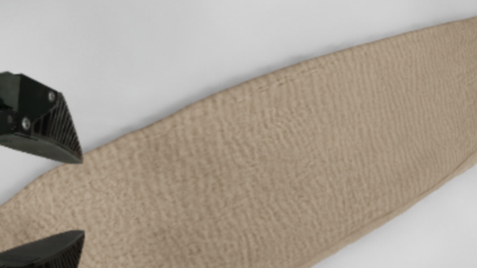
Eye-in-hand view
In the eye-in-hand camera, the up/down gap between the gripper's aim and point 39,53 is 4.4 in up.
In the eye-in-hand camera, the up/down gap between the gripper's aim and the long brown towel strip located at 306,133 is 2.0 in up.
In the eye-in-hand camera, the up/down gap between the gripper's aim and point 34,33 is 5.1 in up.
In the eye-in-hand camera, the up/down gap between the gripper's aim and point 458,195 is 0.2 in down.
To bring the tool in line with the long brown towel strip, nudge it right.
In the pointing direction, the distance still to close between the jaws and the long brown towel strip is 3.5 in.
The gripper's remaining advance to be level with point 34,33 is 1.3 in.
